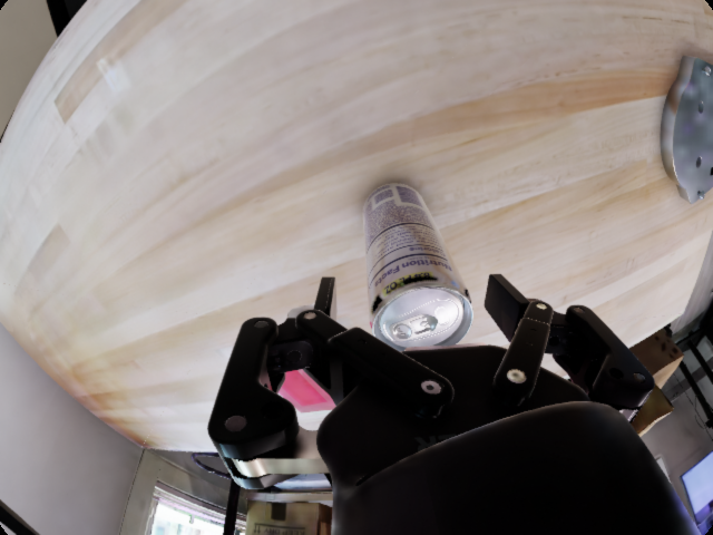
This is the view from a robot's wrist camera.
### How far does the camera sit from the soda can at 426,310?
The estimated depth of the soda can at 426,310 from the camera is 13.9 centimeters.

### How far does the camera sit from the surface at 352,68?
The estimated depth of the surface at 352,68 from the camera is 18.6 centimeters.

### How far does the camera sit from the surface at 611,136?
The estimated depth of the surface at 611,136 from the camera is 20.1 centimeters.

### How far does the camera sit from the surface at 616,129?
The estimated depth of the surface at 616,129 from the camera is 19.6 centimeters.

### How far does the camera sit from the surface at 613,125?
The estimated depth of the surface at 613,125 from the camera is 19.4 centimeters.

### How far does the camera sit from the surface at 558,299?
The estimated depth of the surface at 558,299 from the camera is 31.6 centimeters.

